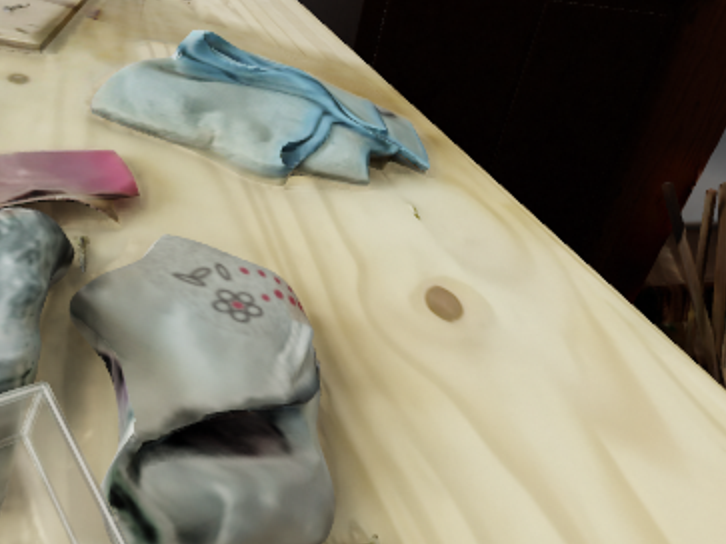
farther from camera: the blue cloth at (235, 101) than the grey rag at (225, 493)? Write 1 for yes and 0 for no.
1
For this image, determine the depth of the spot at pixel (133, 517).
Approximately 16.0 cm.
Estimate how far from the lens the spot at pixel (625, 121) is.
Approximately 154.0 cm.
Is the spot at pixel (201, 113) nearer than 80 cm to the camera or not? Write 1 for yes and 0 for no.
1
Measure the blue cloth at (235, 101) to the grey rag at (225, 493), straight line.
Approximately 25.6 cm.
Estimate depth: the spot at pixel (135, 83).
Approximately 39.1 cm.
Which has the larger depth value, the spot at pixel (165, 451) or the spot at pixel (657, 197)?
The spot at pixel (657, 197).
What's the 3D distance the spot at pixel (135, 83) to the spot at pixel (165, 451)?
Approximately 26.5 cm.
